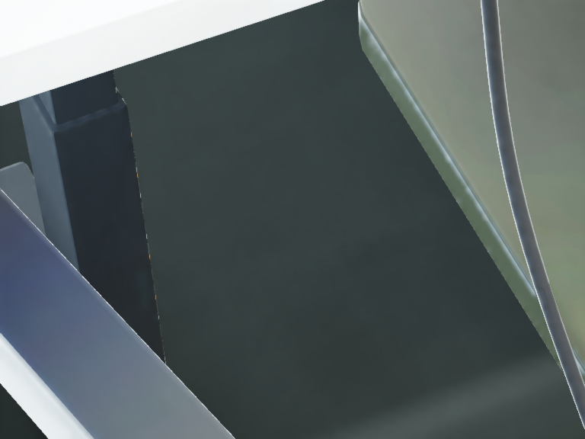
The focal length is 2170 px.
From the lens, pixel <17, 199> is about 6 ft away.
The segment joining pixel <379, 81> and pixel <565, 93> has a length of 4 ft.
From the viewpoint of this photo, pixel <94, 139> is 4 ft away.
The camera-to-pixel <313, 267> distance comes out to 6 ft.
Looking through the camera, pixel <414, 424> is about 6 ft away.
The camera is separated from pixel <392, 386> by 6 ft.
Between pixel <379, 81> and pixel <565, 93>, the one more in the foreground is pixel <565, 93>.
